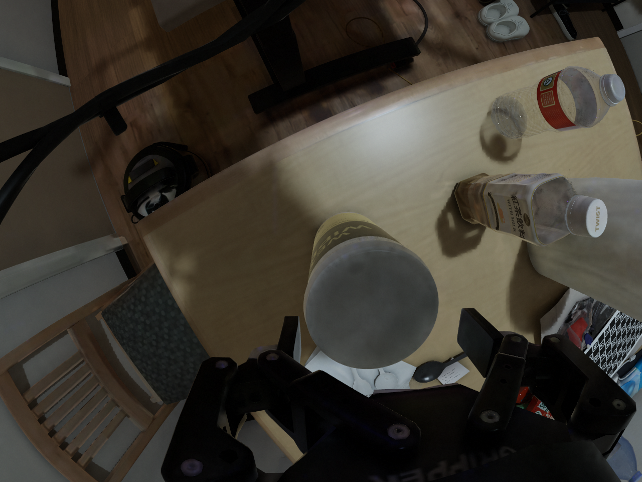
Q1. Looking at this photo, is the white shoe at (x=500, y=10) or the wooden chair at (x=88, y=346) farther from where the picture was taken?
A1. It's the white shoe.

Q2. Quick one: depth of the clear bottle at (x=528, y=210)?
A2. It's roughly 0.213 meters from the lens.

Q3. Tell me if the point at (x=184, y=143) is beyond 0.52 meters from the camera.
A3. Yes

